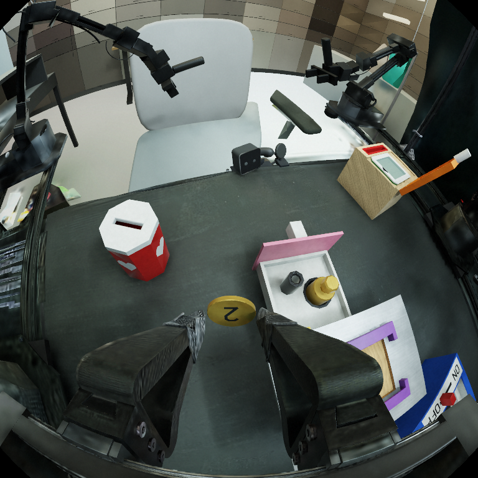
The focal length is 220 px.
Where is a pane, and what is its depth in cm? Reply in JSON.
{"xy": [383, 160], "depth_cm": 33.9}
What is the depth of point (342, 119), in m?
0.60
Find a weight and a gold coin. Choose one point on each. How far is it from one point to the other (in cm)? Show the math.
Weight: pixel (318, 289), depth ≈ 23.5 cm
Gold coin: pixel (226, 312), depth ≈ 11.8 cm
Gap in the image plane ≈ 9.9 cm
Depth gap = 23.5 - 11.8 = 11.7 cm
Straight-line distance = √(gap in the image plane² + depth gap²) = √(9.9² + 11.7²) = 15.3 cm
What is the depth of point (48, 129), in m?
0.32
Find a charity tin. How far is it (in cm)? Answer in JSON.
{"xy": [134, 241], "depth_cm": 20.2}
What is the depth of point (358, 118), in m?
0.58
